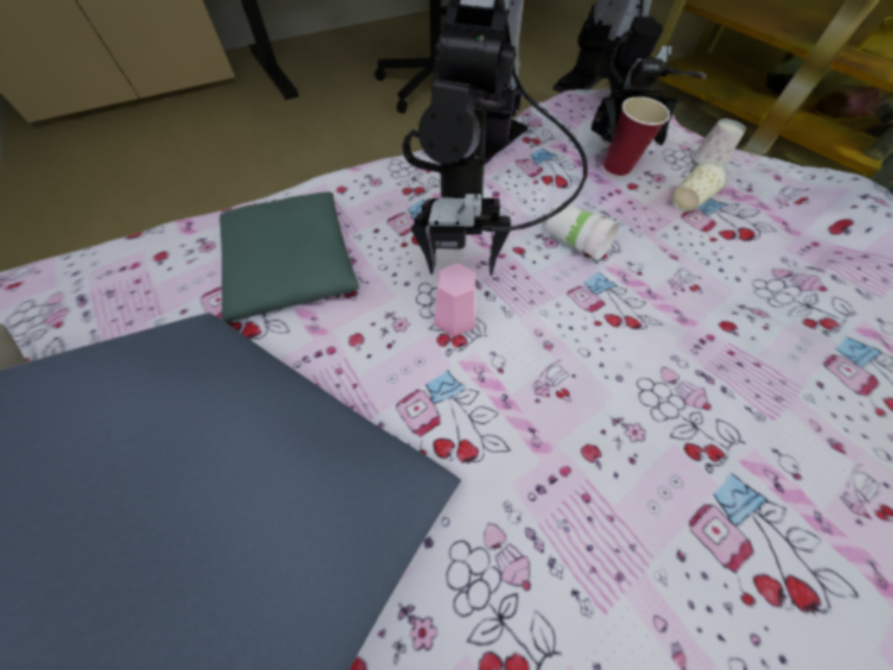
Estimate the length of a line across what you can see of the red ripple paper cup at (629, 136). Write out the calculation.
Actual size ≈ 7.8 cm
Endpoints: (615, 126), (647, 149)
Apparent size = √((647 - 615)² + (149 - 126)²) = 39 px
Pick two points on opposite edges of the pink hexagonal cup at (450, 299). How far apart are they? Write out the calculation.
Actual size ≈ 5.2 cm
Endpoints: (437, 298), (475, 301)
Apparent size = √((475 - 437)² + (301 - 298)²) = 38 px
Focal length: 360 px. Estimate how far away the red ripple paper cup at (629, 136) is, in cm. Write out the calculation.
Distance = focal length · actual size / apparent size = 360 · 7.8 / 39 = 72.0 cm
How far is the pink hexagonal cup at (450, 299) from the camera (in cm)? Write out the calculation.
Distance = focal length · actual size / apparent size = 360 · 5.2 / 38 = 49.3 cm
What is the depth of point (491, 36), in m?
0.375
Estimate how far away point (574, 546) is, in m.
0.394
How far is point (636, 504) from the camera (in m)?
0.410
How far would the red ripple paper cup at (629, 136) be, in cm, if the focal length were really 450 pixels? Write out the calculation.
Distance = focal length · actual size / apparent size = 450 · 7.8 / 39 = 90.0 cm
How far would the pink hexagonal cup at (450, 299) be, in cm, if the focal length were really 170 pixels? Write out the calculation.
Distance = focal length · actual size / apparent size = 170 · 5.2 / 38 = 23.3 cm
